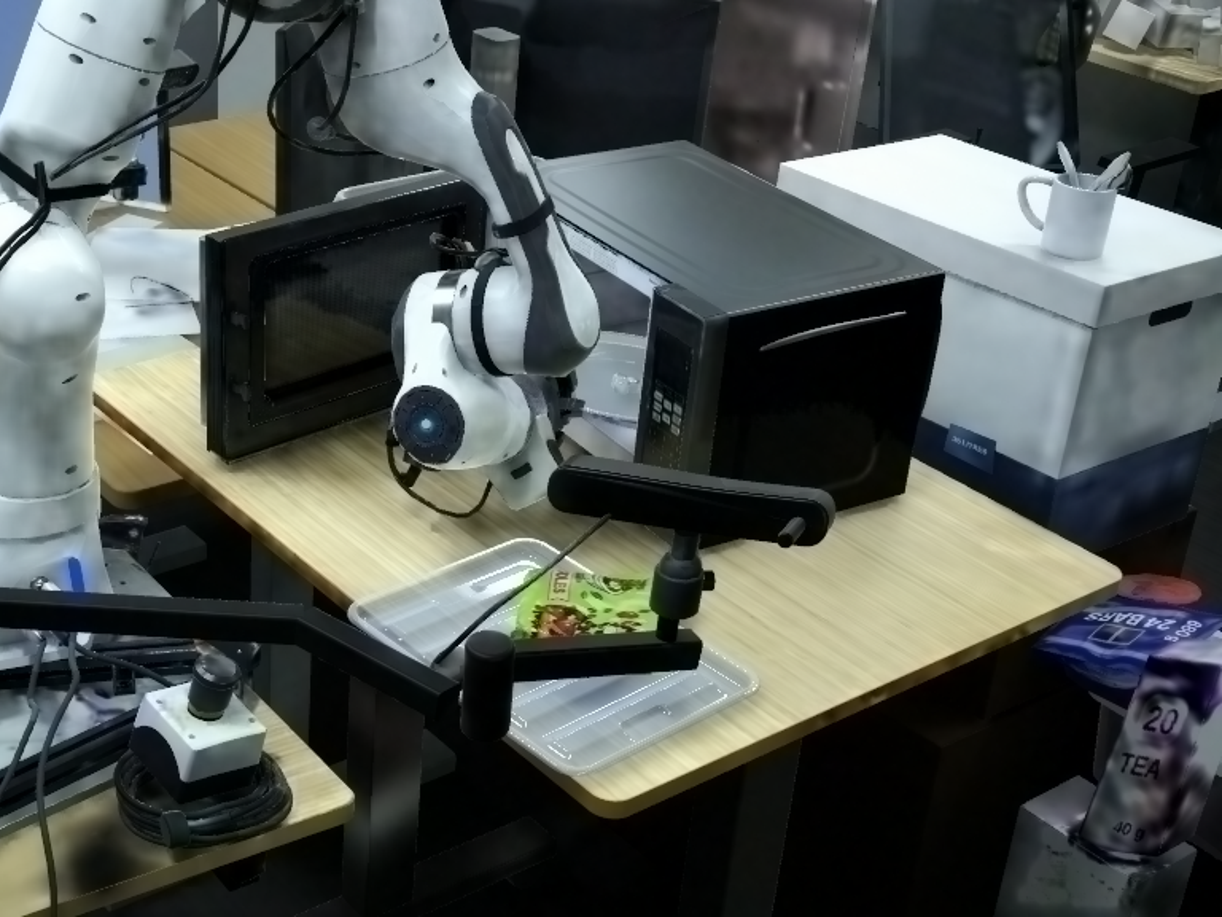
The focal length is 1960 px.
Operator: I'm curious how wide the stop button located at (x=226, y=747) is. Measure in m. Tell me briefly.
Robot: 0.09m
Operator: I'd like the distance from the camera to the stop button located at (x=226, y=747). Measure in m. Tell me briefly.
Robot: Estimated at 1.53m.
